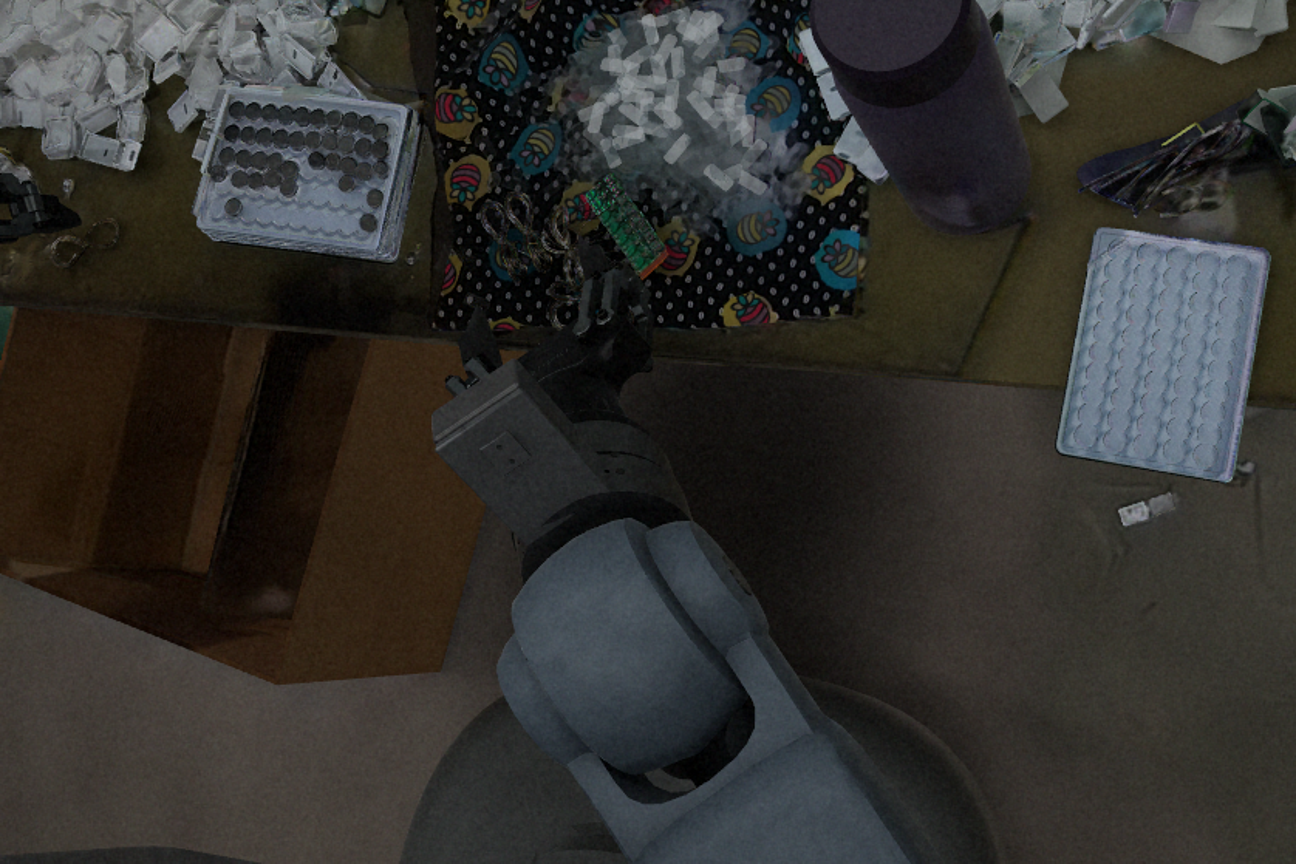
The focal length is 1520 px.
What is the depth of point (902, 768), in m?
1.28
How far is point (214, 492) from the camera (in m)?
1.75
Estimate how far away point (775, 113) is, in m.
0.90
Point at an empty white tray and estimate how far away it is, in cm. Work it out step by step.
Pixel: (1163, 367)
Edges: (1142, 469), (1182, 238)
Span in pixels = √((1182 - 1142)² + (469 - 238)²) = 234 px
Real span ≈ 12.9 cm
Distance from the camera = focal length · real span / span in pixels = 1520 · 12.9 / 234 = 83.8 cm
